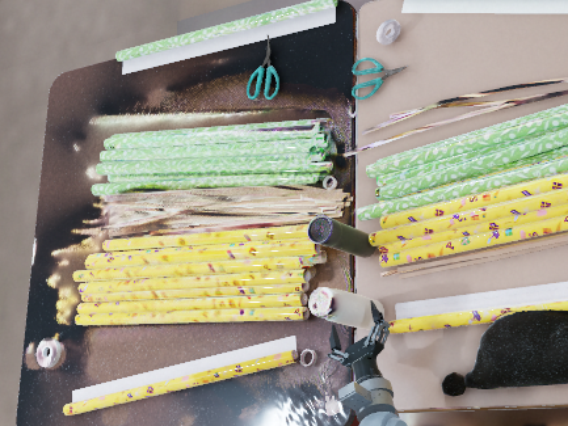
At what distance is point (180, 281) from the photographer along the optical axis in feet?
8.11

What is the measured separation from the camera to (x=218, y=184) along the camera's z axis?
8.214 feet

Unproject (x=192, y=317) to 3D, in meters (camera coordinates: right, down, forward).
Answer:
(-0.214, 0.247, 2.458)

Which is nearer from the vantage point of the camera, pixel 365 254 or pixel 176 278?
pixel 365 254

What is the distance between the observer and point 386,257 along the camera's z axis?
2.17m

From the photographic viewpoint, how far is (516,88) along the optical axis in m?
2.10

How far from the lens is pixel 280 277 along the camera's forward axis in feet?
7.55

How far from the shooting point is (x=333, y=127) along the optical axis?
2364mm

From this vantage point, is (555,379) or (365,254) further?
(365,254)

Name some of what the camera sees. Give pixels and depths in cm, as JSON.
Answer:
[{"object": "green paper roll", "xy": [449, 0], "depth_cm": 225.2}]

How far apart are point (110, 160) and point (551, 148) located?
121.9 cm

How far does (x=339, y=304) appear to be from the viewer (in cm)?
204.2

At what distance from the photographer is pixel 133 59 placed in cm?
282.1

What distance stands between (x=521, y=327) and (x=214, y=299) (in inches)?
31.21

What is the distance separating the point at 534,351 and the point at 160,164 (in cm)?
111.2

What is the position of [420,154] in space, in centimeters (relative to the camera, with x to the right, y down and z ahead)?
(28.9, -12.5, 215.5)

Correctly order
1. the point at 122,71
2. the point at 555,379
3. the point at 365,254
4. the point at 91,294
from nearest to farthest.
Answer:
1. the point at 555,379
2. the point at 365,254
3. the point at 91,294
4. the point at 122,71

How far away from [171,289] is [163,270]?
0.05m
